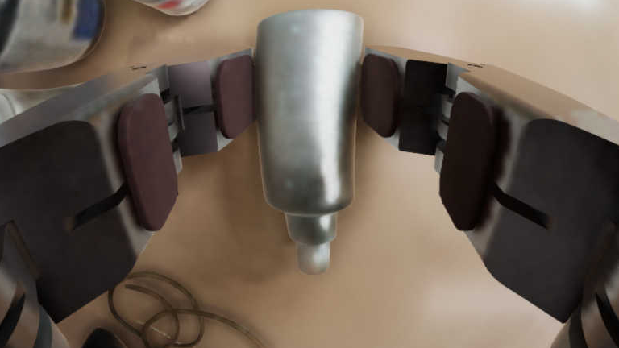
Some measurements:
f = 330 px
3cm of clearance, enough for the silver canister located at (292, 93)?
no
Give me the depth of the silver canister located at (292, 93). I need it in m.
The silver canister located at (292, 93) sits about 0.121m away.
